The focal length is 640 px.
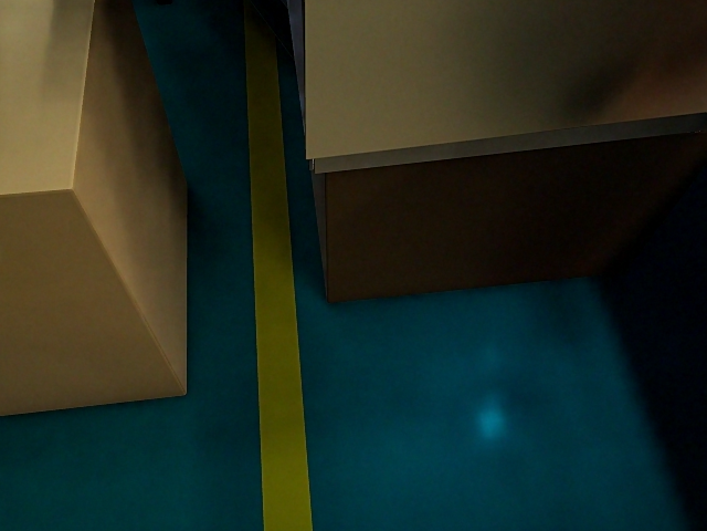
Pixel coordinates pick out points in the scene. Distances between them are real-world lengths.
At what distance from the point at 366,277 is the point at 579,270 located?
0.997ft

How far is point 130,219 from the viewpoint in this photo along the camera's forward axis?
60.9 cm

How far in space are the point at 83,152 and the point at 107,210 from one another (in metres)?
0.06

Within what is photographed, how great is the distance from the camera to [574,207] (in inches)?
29.85

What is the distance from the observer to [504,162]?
668 millimetres

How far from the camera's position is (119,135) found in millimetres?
598

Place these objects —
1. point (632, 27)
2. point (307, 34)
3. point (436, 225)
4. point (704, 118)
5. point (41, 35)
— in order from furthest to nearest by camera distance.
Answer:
point (436, 225) > point (704, 118) > point (41, 35) > point (632, 27) > point (307, 34)

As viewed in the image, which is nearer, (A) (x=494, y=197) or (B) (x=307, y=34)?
(B) (x=307, y=34)

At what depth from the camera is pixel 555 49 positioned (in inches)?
18.76

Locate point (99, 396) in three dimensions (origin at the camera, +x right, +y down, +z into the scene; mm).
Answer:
(-305, 158, 775)

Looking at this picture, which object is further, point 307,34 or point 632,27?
point 632,27

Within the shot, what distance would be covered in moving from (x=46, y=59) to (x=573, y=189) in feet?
1.78

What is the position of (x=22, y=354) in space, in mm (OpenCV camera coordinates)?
(-337, 91, 656)

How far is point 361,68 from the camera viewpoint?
46.3cm

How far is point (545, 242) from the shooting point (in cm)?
81.9

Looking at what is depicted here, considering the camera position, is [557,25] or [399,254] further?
[399,254]

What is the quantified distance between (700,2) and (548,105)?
12.8 cm

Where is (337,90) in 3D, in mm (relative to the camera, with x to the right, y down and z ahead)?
(-12, -127, 469)

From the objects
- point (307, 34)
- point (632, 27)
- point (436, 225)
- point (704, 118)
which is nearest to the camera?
point (307, 34)

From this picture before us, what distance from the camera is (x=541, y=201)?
739mm

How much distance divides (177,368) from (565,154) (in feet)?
1.64

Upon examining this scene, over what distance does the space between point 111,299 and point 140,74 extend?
277 millimetres

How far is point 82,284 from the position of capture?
1.836 ft
